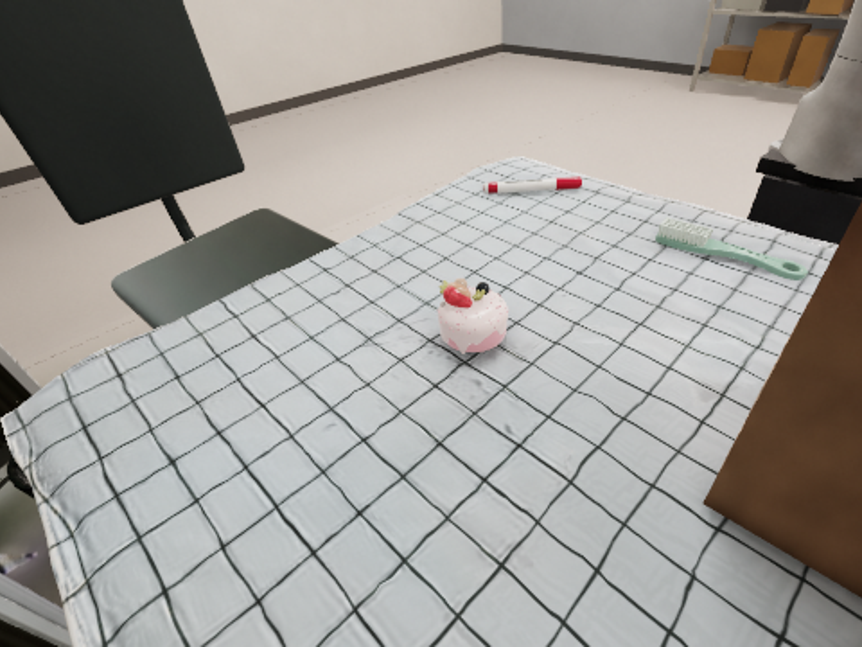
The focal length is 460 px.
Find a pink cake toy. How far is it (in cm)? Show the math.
Position in the image: (482, 311)
Opposite edges: (438, 316), (507, 316)
Size in pixels = 507 − 438 = 69 px
True size ≈ 6.4 cm
Depth = focal length × true size / size in pixels = 460 × 6.4 / 69 = 42.7 cm
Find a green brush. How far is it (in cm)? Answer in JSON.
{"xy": [676, 236], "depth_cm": 54.4}
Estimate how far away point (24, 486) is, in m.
0.83
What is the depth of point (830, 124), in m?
0.62
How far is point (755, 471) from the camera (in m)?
0.27
